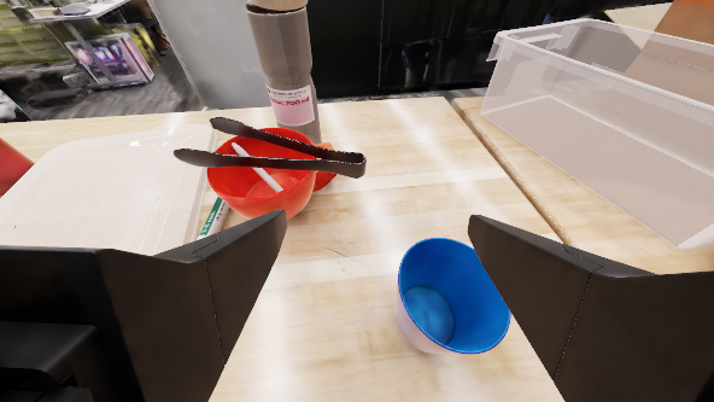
left/right distance from the fingertips to the grey bottle at (282,48)
Roughly is fine.
Left 0.10 m.
Please tell me how far I should go up or down in the tool frame to center on the clear plastic tub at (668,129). Roughly is fine.
Up 0.03 m.
What's the remaining forward stroke to the clear plastic tub? Roughly is fine.
~0.18 m.
How far sideways, vertically and forward or back is the spot at pixel (411,274) from the tool tip? Roughly is fine.
Right 0.05 m, down 0.11 m, forward 0.10 m.
Question for the scene: gripper goes 0.14 m ahead in its facing direction — is the grey bottle at (282,48) still beyond it?
Yep.
With respect to the gripper, is the clear plastic tub located on the left or on the right?
Right.
Relative to my gripper, is the spot at pixel (423,322) on the left or the right?
Right.
